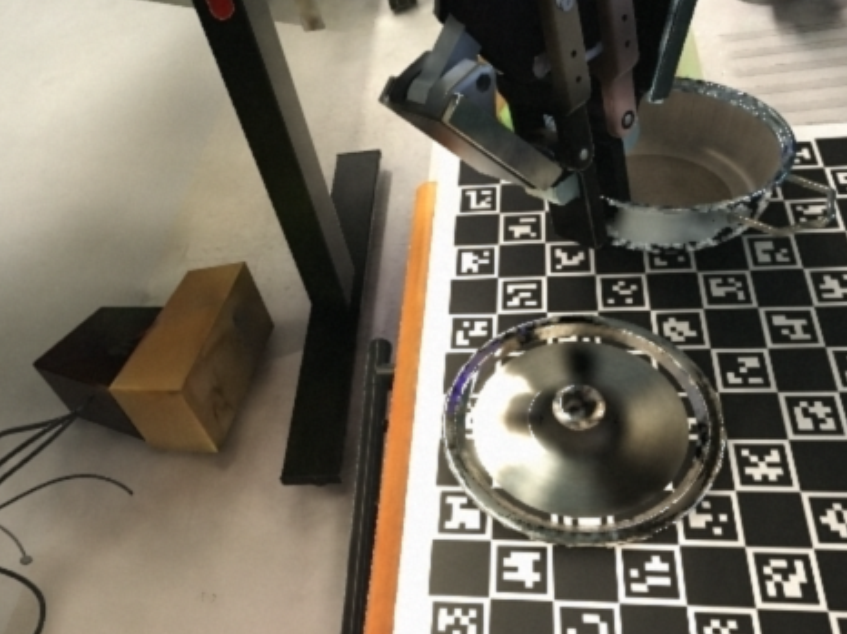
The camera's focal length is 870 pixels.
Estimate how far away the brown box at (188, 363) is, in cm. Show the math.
Real size ≈ 26.2 cm
Edges: (151, 448), (233, 263)
Size in pixels = √((233 − 151)² + (448 − 263)²) = 202 px
Depth = focal length × real size / size in pixels = 870 × 26.2 / 202 = 112.8 cm
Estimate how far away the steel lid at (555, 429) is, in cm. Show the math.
Real size ≈ 7.6 cm
Edges: (472, 429), (688, 429)
Size in pixels = 688 − 472 = 216 px
Depth = focal length × real size / size in pixels = 870 × 7.6 / 216 = 30.6 cm
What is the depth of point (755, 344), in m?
0.323
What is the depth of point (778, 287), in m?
0.339
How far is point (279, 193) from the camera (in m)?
1.010
